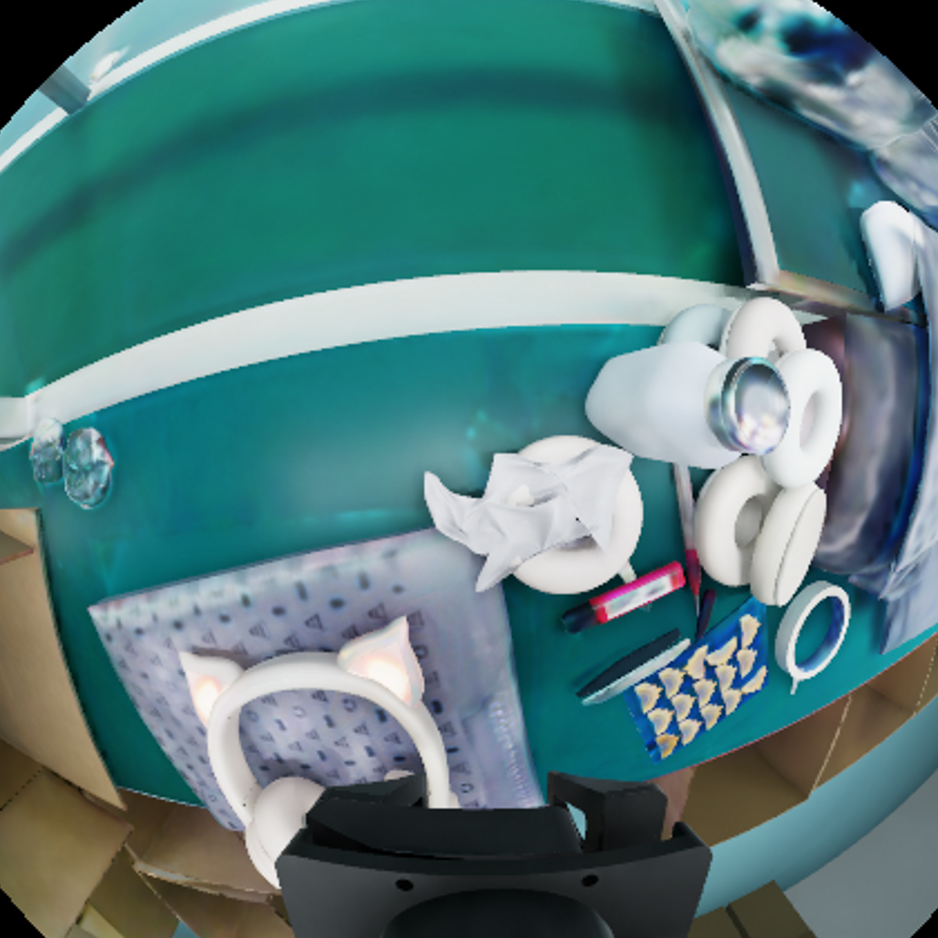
- How far left/right must the TCP travel to sit in line with the white cat ear headphones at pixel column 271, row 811? Answer in a sentence.
- With respect to the gripper tips, the lateral displacement of the white cat ear headphones is 13.7 centimetres left.
- Would moving the gripper 8.7 centimetres in its pointing direction leave it still before the white cat ear headphones? Return a boolean.
- False
- How far in front of the end effector tip, along its axis, is the spot at pixel column 237, row 358? Answer in a sentence.
- The remaining forward travel before the fingers are even with the spot at pixel column 237, row 358 is 3.6 centimetres.
- What side-to-side motion aligns the claw with the crumpled white sheet @ column 595, row 496? Answer in a sentence.
- The lateral offset of the crumpled white sheet @ column 595, row 496 from the gripper fingertips is 6.2 centimetres right.
- Relative to my fingertips, how far to the side is the spot at pixel column 222, row 592? Answer in a sentence.
- Measured sideways from the fingers, the position of the spot at pixel column 222, row 592 is 16.6 centimetres left.
- How far should I advance the hand so its fingertips are level with the spot at pixel column 588, row 322? Answer in a sentence.
- Depth-wise, along the approach, the spot at pixel column 588, row 322 lies in front of the fingers by 4.8 centimetres.
- how far is the crumpled white sheet @ column 595, row 496 off the gripper line vertically in the hand cam
Answer in a sentence.
- According to the wrist camera, the crumpled white sheet @ column 595, row 496 sits relative to the claw's center line at 13.9 centimetres up.
- Give the along-axis distance from the fingertip plane to the crumpled white sheet @ column 595, row 496. Answer in a sentence.
- The axial distance from the jaws to the crumpled white sheet @ column 595, row 496 is 5.1 centimetres.
